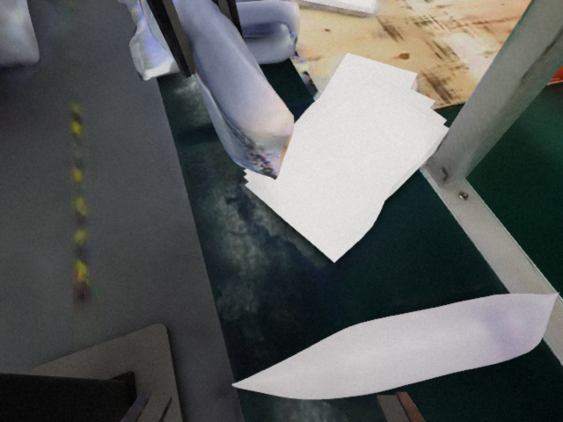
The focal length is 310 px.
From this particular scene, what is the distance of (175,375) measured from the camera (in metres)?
0.940

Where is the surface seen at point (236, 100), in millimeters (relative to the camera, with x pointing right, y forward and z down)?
(-32, 218, -77)

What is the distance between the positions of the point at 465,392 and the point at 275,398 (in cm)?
17.0

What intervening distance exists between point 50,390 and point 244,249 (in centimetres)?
56.4

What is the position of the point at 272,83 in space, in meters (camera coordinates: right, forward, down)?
(-0.015, 0.492, -0.203)

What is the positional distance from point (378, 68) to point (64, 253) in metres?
1.243

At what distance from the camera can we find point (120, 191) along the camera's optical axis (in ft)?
4.301

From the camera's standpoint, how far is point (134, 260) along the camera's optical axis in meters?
1.154

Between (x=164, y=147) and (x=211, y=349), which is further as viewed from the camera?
(x=164, y=147)

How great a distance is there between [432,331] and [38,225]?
147.6 cm

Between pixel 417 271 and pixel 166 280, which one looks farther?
pixel 166 280

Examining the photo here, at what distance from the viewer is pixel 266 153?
0.808 ft

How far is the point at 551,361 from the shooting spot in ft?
0.953

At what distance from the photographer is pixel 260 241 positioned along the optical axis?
0.354m

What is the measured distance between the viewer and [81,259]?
1156 mm

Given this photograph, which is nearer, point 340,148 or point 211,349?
point 340,148

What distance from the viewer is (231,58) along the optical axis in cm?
22.7

